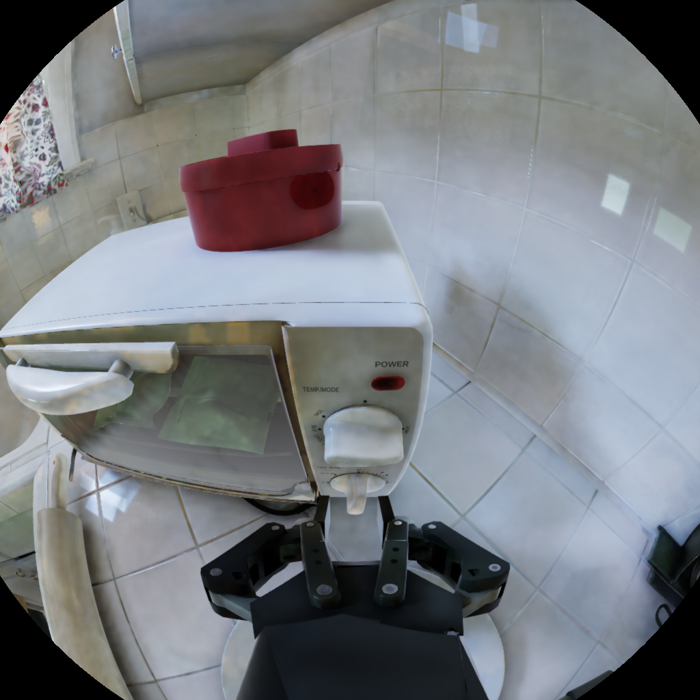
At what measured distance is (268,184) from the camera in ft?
0.456

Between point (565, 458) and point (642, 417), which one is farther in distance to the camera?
point (565, 458)

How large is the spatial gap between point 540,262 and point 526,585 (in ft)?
0.985

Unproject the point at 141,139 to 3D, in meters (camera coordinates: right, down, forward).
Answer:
(-0.551, -0.554, 0.467)

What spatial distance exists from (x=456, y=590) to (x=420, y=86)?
16.66 inches

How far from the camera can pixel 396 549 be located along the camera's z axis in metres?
0.109

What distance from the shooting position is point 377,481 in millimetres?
184

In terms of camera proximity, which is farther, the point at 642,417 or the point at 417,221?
the point at 417,221

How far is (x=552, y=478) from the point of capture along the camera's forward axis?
0.782ft

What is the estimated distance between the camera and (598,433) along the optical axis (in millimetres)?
213

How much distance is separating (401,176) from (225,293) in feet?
0.979

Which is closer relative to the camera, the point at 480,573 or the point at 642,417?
the point at 480,573

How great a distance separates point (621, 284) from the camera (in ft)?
0.515

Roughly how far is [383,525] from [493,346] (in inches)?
9.70

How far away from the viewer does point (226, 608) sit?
3.15 inches

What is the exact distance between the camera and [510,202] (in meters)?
0.218

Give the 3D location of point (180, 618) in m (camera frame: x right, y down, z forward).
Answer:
(-0.147, 0.233, 0.138)
